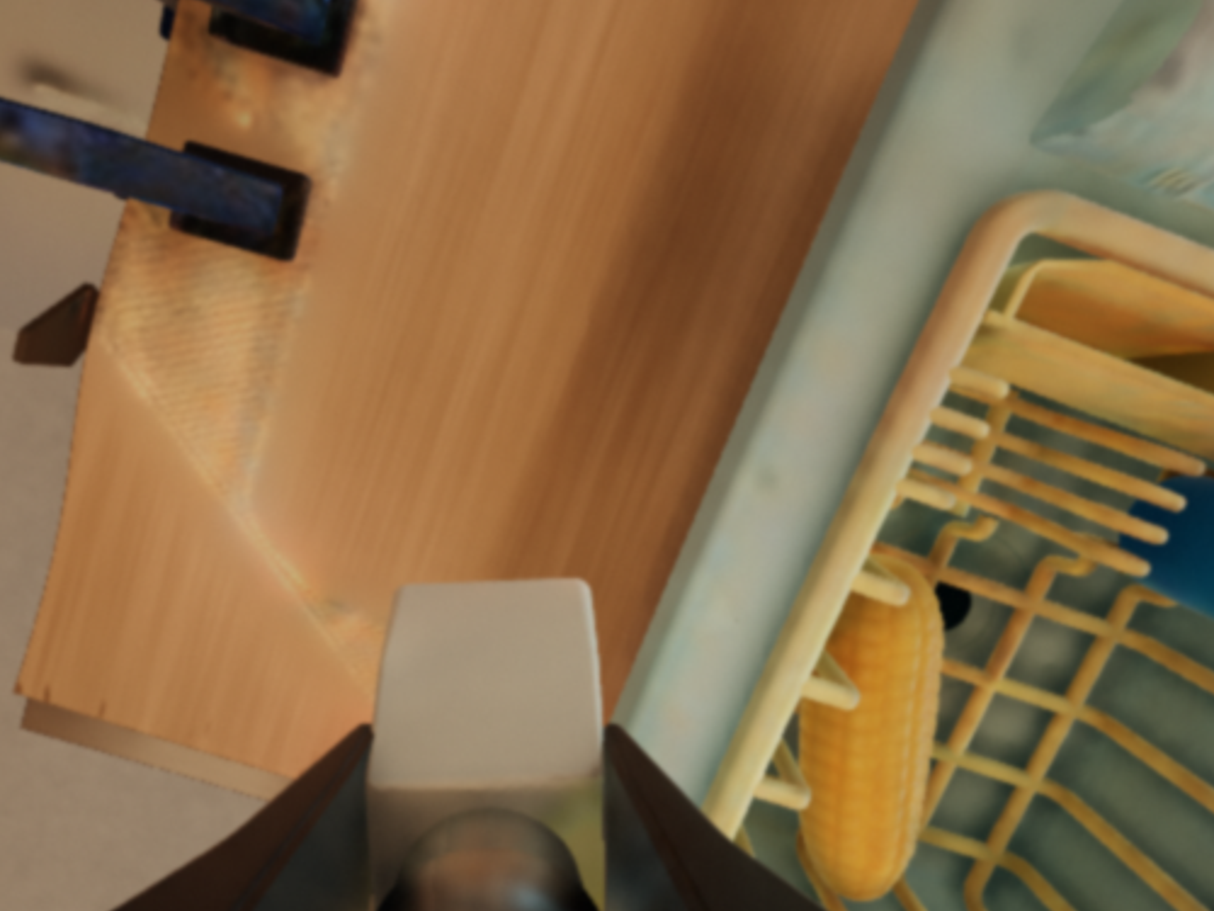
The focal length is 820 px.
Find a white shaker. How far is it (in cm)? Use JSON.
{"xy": [513, 883], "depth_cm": 8.0}
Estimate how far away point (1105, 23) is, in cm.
15.2
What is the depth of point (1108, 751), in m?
0.233
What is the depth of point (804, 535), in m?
0.172
